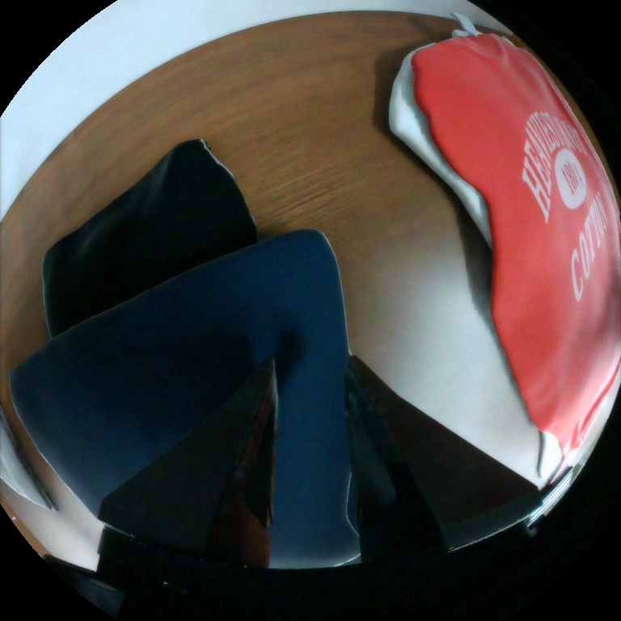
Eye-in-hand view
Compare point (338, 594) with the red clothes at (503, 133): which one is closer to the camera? point (338, 594)
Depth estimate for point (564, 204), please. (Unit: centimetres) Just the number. 14.2
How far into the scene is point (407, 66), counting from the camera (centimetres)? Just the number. 13.4
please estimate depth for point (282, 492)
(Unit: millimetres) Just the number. 116
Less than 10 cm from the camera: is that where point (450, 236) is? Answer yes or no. no
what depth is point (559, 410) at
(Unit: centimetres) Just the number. 17.1
